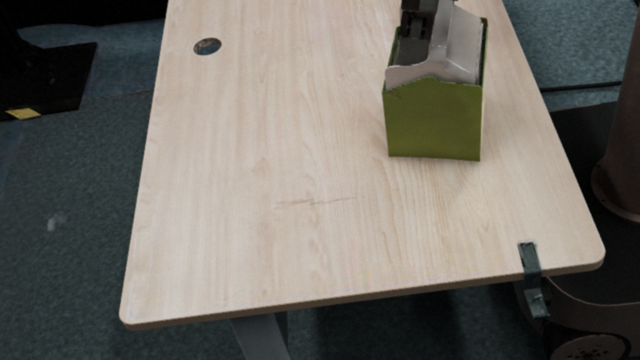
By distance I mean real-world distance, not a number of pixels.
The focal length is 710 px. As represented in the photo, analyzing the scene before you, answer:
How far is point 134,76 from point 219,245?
4.747ft

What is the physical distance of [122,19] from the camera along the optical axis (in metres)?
2.447

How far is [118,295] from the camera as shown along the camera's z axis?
167.2 cm

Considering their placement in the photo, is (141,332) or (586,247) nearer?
(586,247)

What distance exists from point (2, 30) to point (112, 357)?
47.45 inches

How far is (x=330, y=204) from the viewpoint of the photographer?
3.132ft

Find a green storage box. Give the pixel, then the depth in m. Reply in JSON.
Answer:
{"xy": [431, 129], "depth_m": 0.938}

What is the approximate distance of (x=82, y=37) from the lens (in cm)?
243.7

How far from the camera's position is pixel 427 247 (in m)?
0.884

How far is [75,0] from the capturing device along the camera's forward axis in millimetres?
2405

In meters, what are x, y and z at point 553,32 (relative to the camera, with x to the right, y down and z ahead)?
(0.692, -0.435, 2.091)

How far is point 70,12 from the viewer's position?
97.03 inches

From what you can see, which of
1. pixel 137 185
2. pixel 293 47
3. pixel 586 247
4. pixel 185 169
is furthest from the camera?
pixel 137 185

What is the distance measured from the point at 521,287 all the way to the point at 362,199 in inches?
22.98

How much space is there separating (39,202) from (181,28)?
2.886 ft

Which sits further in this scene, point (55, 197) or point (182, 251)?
point (55, 197)

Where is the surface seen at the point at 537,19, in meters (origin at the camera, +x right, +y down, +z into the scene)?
(0.659, -0.487, 2.145)

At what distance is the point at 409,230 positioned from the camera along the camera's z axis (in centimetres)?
90.6
